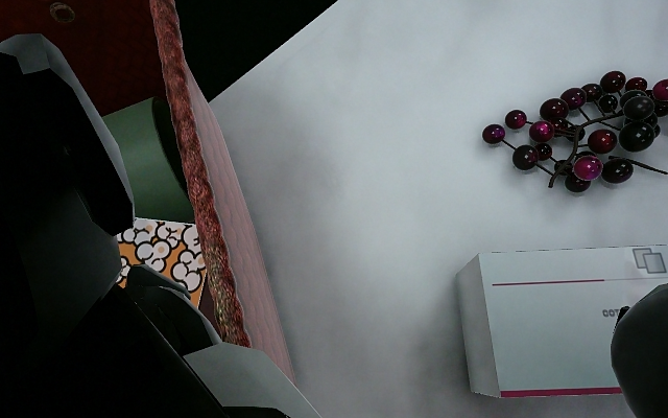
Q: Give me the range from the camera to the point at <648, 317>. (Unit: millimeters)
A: approximately 72 mm
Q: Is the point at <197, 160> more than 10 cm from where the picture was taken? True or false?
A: true
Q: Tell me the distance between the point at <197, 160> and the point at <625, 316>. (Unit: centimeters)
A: approximately 14.5 cm
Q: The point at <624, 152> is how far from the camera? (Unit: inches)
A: approximately 13.3 in
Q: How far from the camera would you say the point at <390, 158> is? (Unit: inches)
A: approximately 13.7 in
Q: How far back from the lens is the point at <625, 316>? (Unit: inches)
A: approximately 3.1 in
